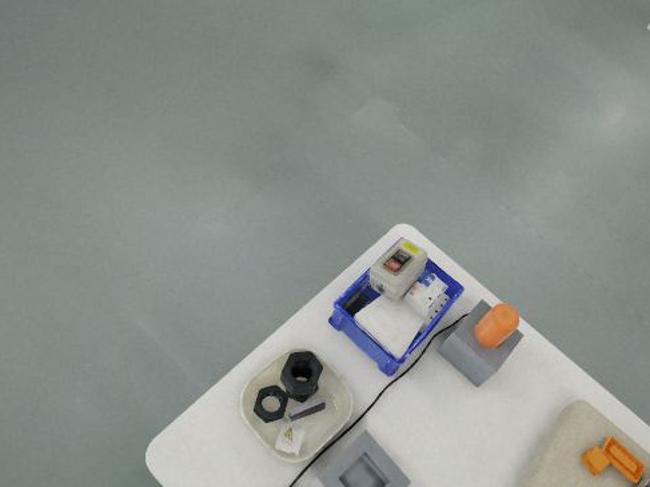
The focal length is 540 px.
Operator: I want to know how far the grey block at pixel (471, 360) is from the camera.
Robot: ~0.870 m
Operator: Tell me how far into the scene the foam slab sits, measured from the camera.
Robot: ~0.854 m
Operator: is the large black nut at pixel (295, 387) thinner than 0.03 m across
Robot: no
